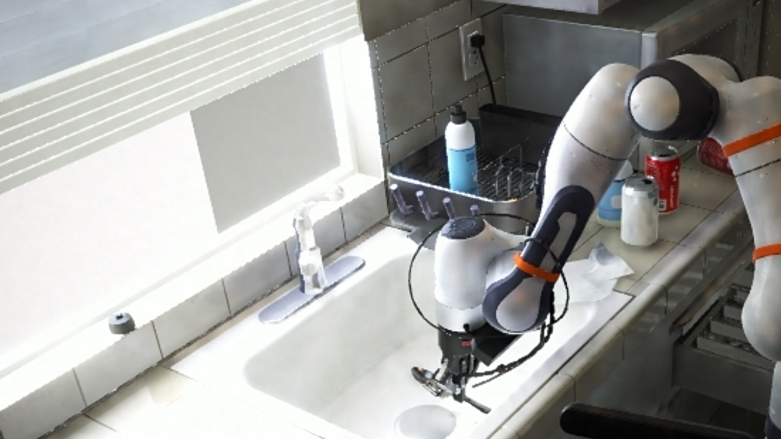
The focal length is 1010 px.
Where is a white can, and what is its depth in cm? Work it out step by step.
Position in the image: (635, 231)
Endpoints: (638, 247), (641, 175)
Span in the image = √((641 - 638)² + (247 - 175)²) = 72 px
Physical span ≈ 13.0 cm
Depth = focal length · physical span / span in the image = 1010 · 13.0 / 72 = 182.4 cm
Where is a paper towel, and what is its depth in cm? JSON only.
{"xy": [588, 283], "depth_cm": 175.8}
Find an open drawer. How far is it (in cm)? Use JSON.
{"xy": [736, 383], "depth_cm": 181.5}
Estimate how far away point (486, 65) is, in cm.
213.4
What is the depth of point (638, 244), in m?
1.848
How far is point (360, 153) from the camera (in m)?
2.014
